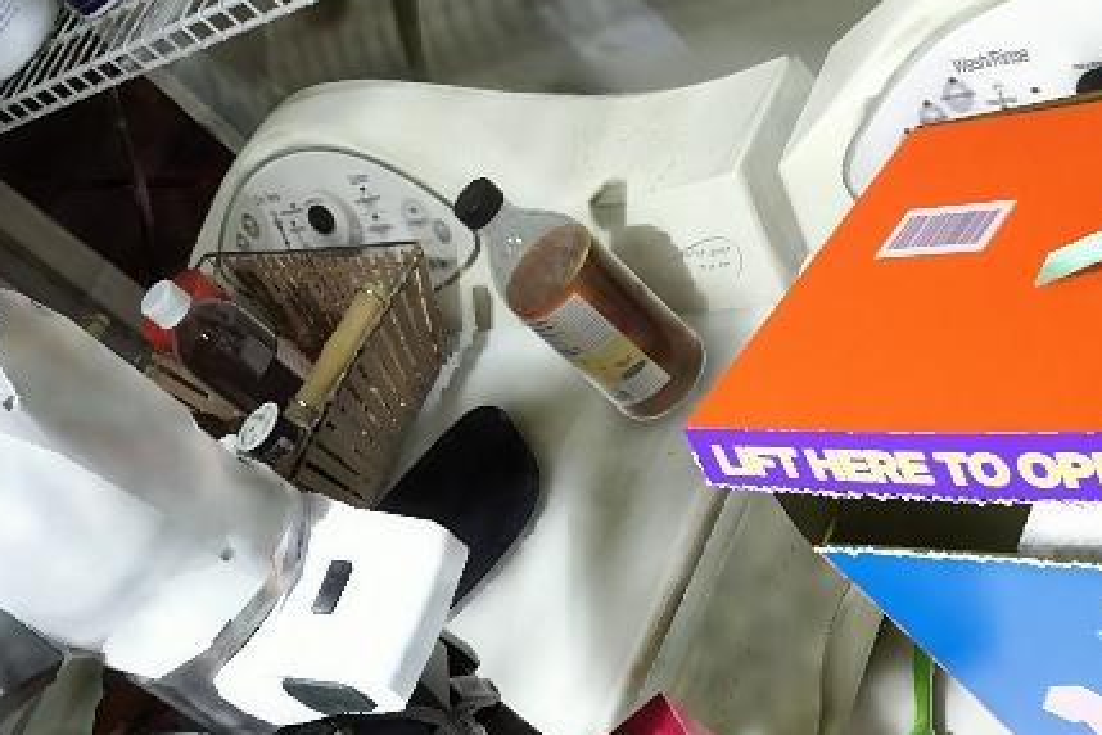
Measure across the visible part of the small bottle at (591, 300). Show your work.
True span ≈ 6.7 cm
Opposite edges: (549, 344), (626, 265)
Apparent span = √((626 − 549)² + (344 − 265)²) = 110 px
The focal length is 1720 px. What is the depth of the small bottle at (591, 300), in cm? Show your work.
Distance = focal length × true span / apparent span = 1720 × 6.7 / 110 = 104.8 cm
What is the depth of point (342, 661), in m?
0.553
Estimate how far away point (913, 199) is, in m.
0.575
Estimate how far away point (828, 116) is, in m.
0.960
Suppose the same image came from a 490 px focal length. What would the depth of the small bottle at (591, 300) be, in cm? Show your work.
Distance = focal length × true span / apparent span = 490 × 6.7 / 110 = 29.8 cm
